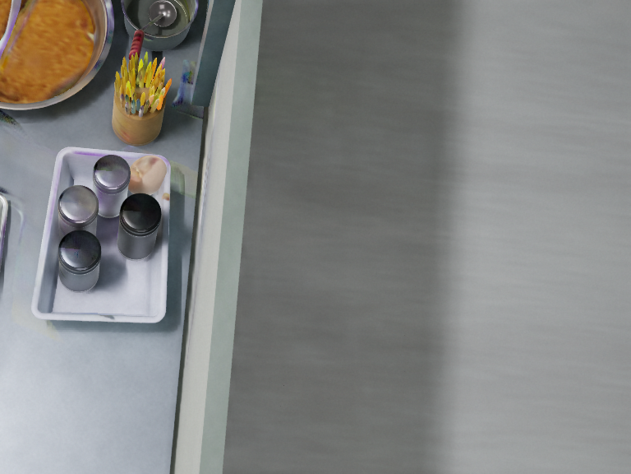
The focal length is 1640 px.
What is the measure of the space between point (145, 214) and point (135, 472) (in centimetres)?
45.5

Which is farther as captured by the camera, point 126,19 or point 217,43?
point 126,19

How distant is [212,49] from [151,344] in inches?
21.11

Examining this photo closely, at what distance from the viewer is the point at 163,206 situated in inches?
113.49

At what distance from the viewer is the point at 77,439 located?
284.4cm

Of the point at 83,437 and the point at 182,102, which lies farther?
the point at 182,102

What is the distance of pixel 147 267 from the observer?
293.8 cm

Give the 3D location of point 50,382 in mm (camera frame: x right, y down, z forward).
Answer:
(-462, 253, 2864)

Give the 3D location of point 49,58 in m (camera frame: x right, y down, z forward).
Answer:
(-0.486, -0.325, 3.005)

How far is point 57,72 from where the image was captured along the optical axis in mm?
2999

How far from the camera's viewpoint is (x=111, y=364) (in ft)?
9.472

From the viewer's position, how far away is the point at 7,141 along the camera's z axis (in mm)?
2966

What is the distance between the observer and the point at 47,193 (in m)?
2.951

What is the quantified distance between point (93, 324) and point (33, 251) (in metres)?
0.170

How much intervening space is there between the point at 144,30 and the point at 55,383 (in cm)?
65.1

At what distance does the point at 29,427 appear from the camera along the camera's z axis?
283.8 cm

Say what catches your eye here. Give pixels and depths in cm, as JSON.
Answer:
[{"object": "shaker", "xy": [78, 271], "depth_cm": 275.9}, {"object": "ladle", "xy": [162, 12], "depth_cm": 306.9}]
